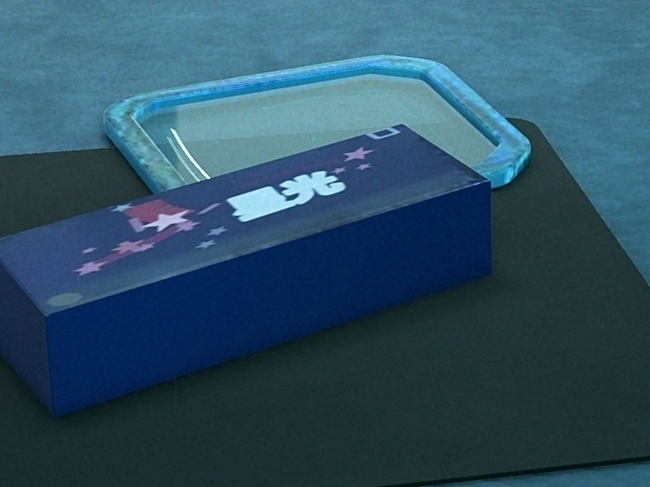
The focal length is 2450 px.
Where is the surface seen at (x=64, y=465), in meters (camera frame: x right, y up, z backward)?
(-0.076, -0.065, -0.716)

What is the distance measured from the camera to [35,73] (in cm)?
97.8

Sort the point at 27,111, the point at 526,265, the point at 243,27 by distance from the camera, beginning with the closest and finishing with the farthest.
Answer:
the point at 526,265 → the point at 27,111 → the point at 243,27

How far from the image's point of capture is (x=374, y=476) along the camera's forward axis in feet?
2.340

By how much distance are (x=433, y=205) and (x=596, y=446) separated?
0.112m

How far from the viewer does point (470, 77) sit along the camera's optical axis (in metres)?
0.983

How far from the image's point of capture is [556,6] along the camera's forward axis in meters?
1.053

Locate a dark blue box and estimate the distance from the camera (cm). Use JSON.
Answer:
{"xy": [419, 221], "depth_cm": 80.1}

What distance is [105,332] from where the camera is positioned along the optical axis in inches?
29.15

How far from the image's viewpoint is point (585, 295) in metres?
0.814

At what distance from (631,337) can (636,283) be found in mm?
38

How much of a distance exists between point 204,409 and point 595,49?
0.331m

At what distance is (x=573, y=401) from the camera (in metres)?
0.753

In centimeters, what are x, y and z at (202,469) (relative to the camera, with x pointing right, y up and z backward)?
(-3.6, -6.6, -71.5)

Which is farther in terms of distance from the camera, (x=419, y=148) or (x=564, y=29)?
(x=564, y=29)

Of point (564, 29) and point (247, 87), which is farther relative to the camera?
point (564, 29)

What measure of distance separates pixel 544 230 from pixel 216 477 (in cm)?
19.5

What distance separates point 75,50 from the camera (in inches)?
39.39
